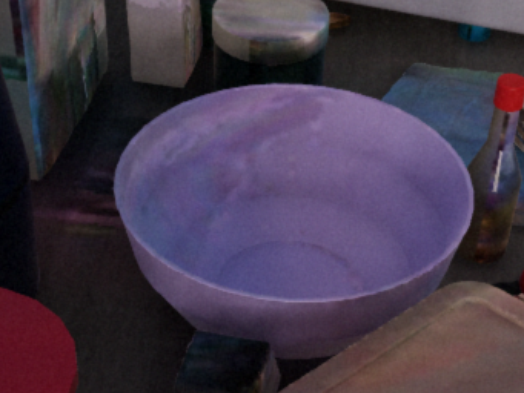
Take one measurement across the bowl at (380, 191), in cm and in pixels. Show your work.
Real size: about 14.7 cm
Opposite edges: (121, 154), (447, 271)
Size in the image = sqrt((447 - 121)^2 + (271 - 154)^2) = 346 px
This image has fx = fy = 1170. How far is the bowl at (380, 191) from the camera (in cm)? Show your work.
Depth = focal length * real size / size in the image = 1170 * 14.7 / 346 = 49.7 cm
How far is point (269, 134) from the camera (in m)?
0.543
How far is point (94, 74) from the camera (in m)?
0.630
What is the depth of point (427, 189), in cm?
52.0
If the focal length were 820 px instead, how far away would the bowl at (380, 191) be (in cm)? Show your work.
Depth = focal length * real size / size in the image = 820 * 14.7 / 346 = 34.8 cm
